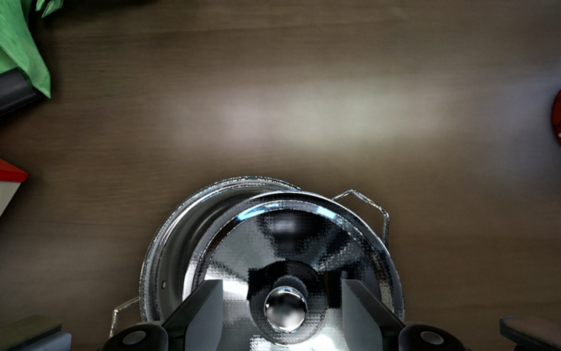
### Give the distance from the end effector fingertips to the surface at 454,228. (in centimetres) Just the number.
11.3

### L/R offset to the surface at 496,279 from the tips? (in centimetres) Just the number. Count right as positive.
12.2

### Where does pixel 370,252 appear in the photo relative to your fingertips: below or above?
Above

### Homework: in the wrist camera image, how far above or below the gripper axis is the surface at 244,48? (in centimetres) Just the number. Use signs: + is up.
13.5

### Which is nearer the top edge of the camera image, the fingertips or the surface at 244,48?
The surface at 244,48

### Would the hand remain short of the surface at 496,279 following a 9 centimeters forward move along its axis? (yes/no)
No

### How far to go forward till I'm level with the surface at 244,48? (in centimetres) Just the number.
4.9

